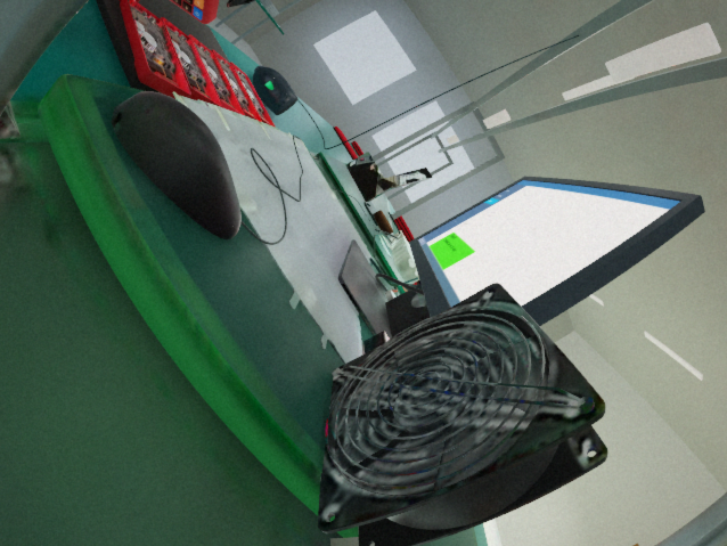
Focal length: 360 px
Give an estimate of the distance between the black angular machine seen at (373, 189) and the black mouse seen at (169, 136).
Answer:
120.7 centimetres
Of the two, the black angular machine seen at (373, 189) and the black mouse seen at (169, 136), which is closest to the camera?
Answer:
the black mouse
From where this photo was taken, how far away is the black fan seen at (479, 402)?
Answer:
17.0 centimetres
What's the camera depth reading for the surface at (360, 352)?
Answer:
34.6 centimetres
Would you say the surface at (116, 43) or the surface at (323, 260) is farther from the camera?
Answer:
the surface at (323, 260)
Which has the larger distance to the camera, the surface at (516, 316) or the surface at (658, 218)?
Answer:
the surface at (658, 218)
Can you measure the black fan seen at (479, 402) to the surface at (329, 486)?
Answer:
8.9 centimetres
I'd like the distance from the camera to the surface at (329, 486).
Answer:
16.6 centimetres
